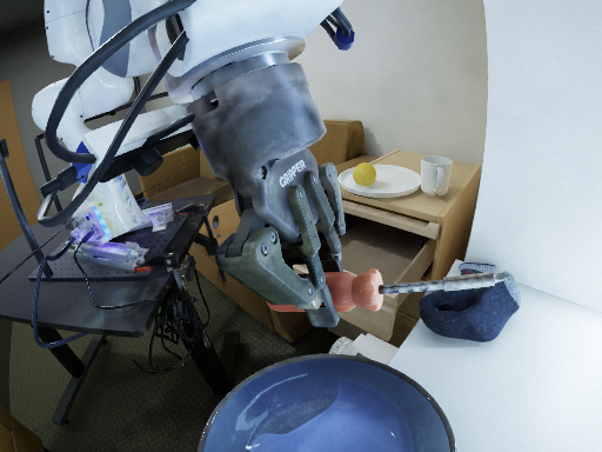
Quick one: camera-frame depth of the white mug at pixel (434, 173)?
694 mm
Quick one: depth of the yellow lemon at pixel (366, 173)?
783 mm
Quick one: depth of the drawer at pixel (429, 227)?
642 mm
